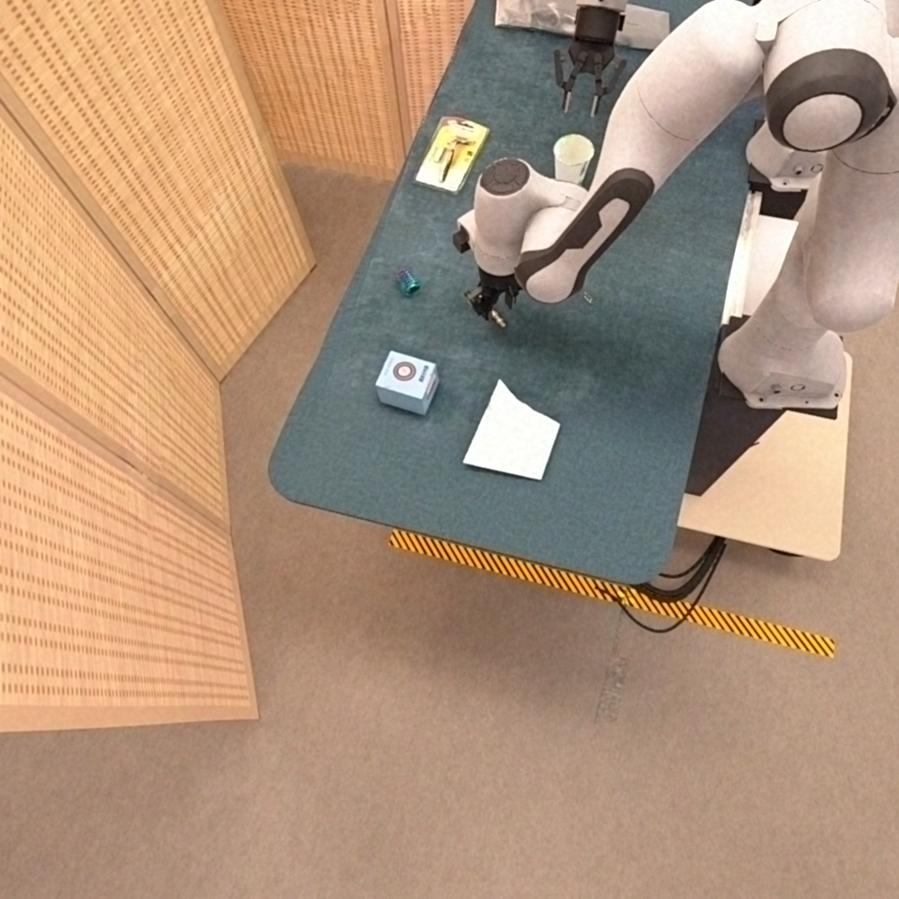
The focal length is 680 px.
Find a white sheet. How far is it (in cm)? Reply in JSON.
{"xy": [508, 435], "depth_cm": 119.0}
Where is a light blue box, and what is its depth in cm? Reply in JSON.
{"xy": [406, 391], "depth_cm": 118.9}
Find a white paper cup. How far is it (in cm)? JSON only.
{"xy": [573, 150], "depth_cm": 139.1}
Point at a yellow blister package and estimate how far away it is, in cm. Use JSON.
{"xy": [442, 170], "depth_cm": 144.7}
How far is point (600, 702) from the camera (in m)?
1.75
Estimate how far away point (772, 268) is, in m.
1.38
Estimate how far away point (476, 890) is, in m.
1.61
